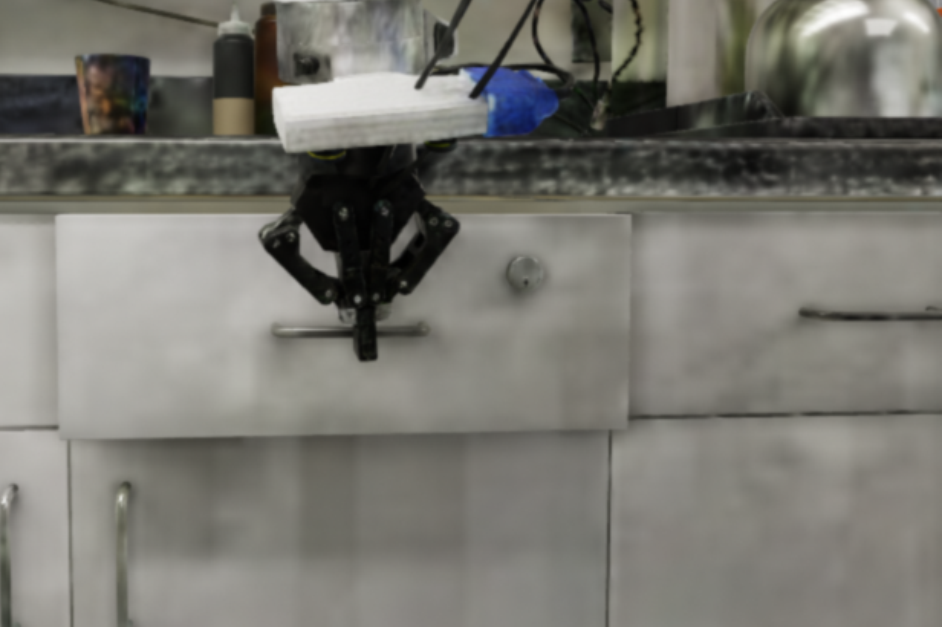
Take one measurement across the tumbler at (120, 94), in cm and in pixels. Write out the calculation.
True size: about 7.8 cm
Endpoints: (79, 94), (148, 94)
Apparent size = 148 - 79 = 69 px
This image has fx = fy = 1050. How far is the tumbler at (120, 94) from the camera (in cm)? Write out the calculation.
Depth = focal length * true size / apparent size = 1050 * 7.8 / 69 = 118.7 cm
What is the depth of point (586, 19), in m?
1.344
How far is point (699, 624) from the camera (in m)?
0.803
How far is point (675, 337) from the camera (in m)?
0.789
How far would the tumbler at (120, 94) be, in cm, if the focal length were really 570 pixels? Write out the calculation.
Depth = focal length * true size / apparent size = 570 * 7.8 / 69 = 64.4 cm
